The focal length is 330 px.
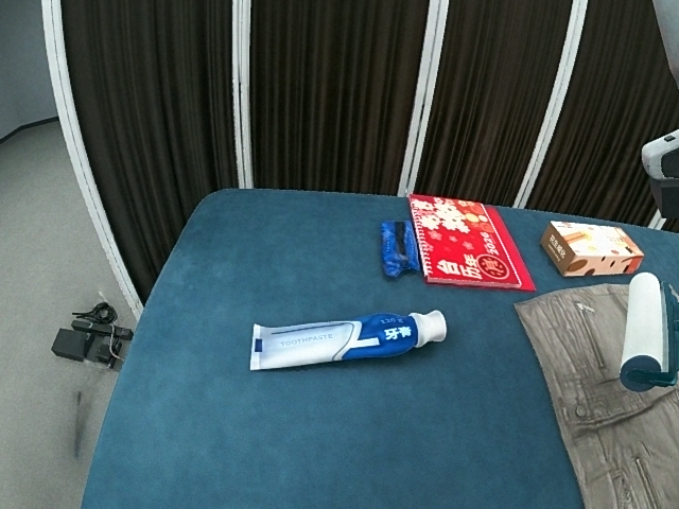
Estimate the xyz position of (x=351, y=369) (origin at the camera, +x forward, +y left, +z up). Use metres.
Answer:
(0.309, -0.012, -0.114)

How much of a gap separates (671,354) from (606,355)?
0.162 m

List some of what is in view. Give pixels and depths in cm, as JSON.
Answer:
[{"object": "lint roller", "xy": [654, 335], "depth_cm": 19.3}, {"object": "red desk calendar", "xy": [469, 244], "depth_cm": 46.2}, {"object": "blue packet", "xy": [396, 260], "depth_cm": 41.4}, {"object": "black box", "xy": [70, 347], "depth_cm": 94.5}]

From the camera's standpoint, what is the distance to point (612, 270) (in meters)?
0.446

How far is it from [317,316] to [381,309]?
0.243 feet

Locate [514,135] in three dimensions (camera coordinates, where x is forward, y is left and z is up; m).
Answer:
(1.018, -0.635, 0.434)

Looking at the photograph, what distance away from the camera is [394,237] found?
45.0 centimetres

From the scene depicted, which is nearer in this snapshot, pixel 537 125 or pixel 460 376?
pixel 460 376

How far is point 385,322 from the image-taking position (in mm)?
312

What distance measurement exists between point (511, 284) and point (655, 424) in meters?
0.293

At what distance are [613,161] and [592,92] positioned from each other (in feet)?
0.876

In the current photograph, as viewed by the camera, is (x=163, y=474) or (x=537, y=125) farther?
(x=537, y=125)

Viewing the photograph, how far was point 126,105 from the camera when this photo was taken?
0.552 metres

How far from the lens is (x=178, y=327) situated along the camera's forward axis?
32.6 cm

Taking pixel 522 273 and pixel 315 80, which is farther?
pixel 315 80

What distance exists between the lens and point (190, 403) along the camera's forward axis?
0.860 ft

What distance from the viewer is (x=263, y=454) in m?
0.236

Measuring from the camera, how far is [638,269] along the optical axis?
47.1 centimetres
